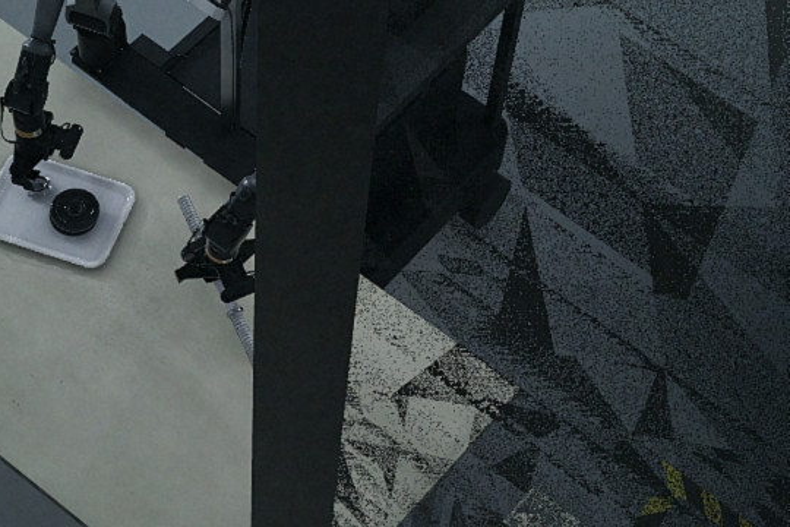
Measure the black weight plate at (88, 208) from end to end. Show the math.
Actual size ≈ 9.3 cm
Edges: (49, 210), (99, 210)
Apparent size = 99 - 49 = 50 px
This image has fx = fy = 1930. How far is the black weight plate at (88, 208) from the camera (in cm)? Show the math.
Distance = focal length * actual size / apparent size = 1930 * 9.3 / 50 = 359.0 cm
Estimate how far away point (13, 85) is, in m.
3.397
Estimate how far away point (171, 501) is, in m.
3.383
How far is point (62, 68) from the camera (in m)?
3.857
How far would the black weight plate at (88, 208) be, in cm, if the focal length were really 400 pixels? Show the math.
Distance = focal length * actual size / apparent size = 400 * 9.3 / 50 = 74.4 cm
